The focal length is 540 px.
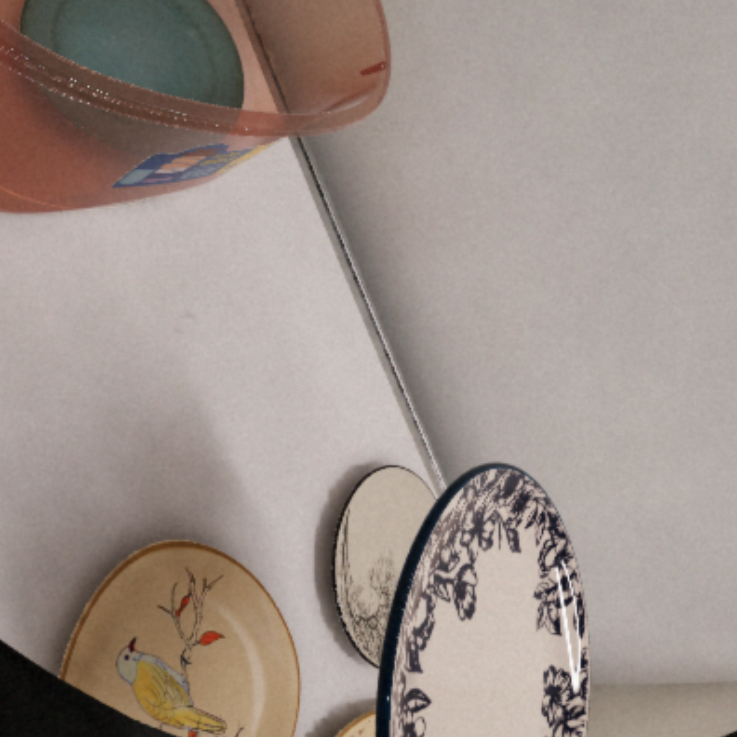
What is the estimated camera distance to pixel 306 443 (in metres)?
0.49

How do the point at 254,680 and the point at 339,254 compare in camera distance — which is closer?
the point at 254,680

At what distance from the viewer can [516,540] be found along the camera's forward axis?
257 mm

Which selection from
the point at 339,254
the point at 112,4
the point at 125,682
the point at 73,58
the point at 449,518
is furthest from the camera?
the point at 339,254

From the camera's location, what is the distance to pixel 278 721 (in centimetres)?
34.8

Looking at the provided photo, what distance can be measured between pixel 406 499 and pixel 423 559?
1.368 feet

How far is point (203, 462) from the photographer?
0.39 metres

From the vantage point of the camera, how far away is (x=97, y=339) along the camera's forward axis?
13.55 inches

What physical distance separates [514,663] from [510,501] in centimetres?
8.3

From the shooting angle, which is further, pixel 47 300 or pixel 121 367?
pixel 121 367

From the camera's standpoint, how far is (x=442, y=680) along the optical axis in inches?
7.15

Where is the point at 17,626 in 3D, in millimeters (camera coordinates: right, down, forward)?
(-213, 134, 248)

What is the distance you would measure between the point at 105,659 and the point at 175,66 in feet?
1.53

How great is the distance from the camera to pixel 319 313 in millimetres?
545

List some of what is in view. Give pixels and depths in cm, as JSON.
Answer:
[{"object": "white plate", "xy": [512, 715], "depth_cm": 21.8}]

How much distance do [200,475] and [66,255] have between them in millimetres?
188

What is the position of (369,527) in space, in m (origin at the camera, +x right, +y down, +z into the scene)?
(-0.001, 0.157, 0.521)

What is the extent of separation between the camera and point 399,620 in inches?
5.82
